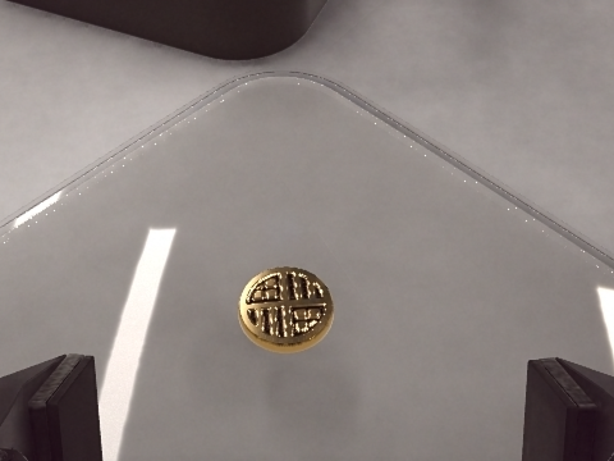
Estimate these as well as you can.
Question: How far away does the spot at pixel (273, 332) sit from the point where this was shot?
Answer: approximately 0.270 m

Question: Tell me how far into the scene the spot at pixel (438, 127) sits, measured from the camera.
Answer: approximately 0.384 m

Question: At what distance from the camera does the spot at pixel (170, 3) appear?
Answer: approximately 0.392 m

